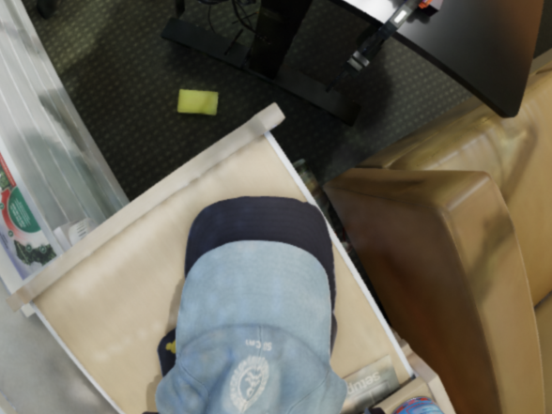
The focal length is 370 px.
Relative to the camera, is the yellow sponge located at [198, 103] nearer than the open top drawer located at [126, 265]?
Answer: nope
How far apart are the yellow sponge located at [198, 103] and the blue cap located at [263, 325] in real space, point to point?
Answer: roughly 32.6 inches
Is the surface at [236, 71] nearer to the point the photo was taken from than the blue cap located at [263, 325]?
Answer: nope
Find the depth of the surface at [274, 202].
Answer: Roughly 14.3 inches.
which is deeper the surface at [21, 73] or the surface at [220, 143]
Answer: The more distant is the surface at [21, 73].
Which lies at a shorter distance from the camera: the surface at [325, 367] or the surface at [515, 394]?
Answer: The surface at [325, 367] is the nearer one.
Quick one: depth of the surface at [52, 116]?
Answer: I'd say 25.7 inches.
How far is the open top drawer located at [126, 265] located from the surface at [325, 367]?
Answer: Straight line: 9.5 inches.
